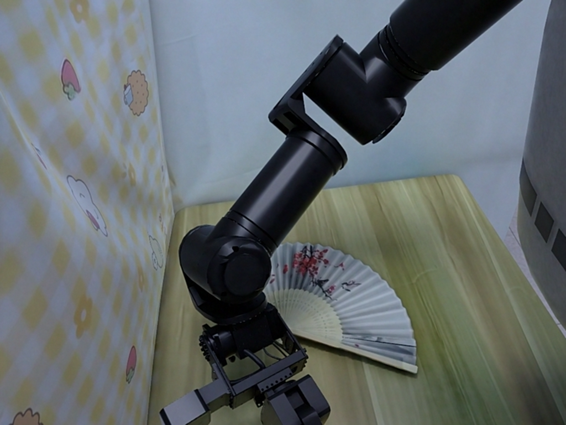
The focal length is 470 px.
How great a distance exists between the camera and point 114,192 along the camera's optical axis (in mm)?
584

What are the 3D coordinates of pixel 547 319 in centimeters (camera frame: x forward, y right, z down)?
(70.2, 39.5, 15.9)

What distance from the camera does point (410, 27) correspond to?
498 millimetres

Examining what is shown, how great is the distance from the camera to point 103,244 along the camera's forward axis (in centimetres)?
47.0

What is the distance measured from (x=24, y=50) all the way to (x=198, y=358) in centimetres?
46.1

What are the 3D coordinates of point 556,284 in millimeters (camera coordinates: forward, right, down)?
(354, 206, 54)

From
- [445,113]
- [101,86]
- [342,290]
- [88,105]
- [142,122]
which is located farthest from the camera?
[445,113]

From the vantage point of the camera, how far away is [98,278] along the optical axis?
441 millimetres

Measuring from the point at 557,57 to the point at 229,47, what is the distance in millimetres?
550

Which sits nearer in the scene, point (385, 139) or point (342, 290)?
point (342, 290)

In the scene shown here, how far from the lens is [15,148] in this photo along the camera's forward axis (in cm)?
31.2

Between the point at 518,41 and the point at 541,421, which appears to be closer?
the point at 541,421

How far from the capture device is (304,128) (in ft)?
1.872

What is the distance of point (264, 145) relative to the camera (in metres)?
0.893

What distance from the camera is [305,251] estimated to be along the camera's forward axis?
0.820m

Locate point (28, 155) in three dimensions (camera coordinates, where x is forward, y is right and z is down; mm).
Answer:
(338, -183, -41)

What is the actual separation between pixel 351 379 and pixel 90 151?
1.470 ft

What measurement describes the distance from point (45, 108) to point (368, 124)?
0.343 meters

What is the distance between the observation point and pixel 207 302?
595 millimetres

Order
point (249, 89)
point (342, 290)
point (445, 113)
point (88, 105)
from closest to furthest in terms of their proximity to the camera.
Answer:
1. point (88, 105)
2. point (342, 290)
3. point (249, 89)
4. point (445, 113)

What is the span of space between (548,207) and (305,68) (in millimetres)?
539

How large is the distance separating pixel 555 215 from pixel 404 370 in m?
0.386
